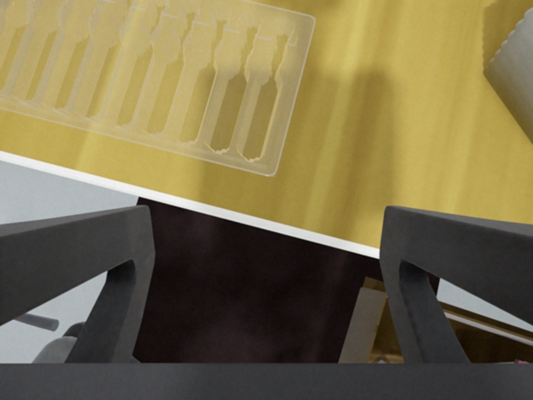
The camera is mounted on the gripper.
| remaining stroke from fingertips to the surface at (x=520, y=62) | 142 mm |
| remaining stroke from fingertips to the surface at (x=517, y=77) | 147 mm |
| remaining stroke from fingertips to the surface at (x=495, y=66) | 161 mm |
| lateral move to align with the surface at (x=520, y=62) | right 131 mm |
| the surface at (x=495, y=66) in-plane gripper correction | right 128 mm and up 17 mm |
| the surface at (x=517, y=77) offset from gripper (L/R) | right 134 mm |
| Up/down to aim the fingers at the surface at (x=517, y=77) (camera frame) | up |
